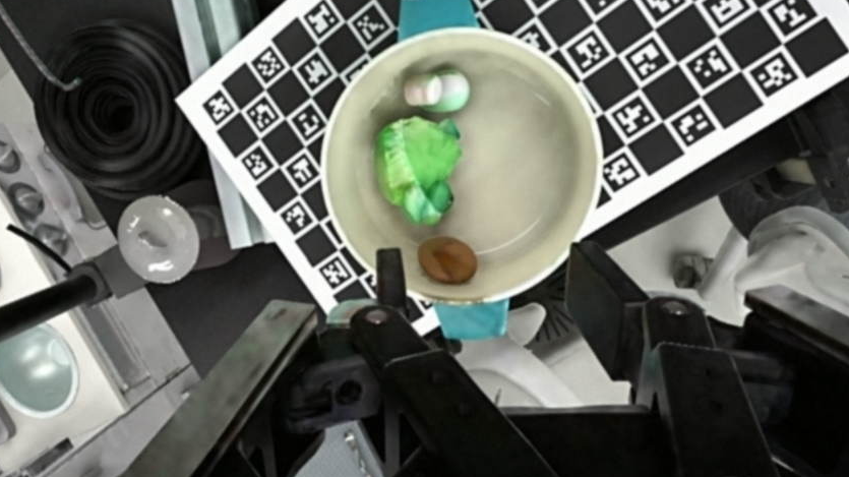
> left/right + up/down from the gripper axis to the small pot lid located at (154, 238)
left: 16.6 cm, down: 6.0 cm
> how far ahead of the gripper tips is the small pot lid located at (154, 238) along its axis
17.3 cm
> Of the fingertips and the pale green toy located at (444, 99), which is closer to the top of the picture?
the pale green toy located at (444, 99)
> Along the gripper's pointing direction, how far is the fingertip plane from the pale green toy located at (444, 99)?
14.7 cm
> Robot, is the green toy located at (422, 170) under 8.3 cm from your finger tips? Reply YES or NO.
NO
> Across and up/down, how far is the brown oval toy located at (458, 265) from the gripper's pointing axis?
right: 1.1 cm, down: 4.8 cm
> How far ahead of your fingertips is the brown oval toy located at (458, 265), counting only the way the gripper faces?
10.9 cm
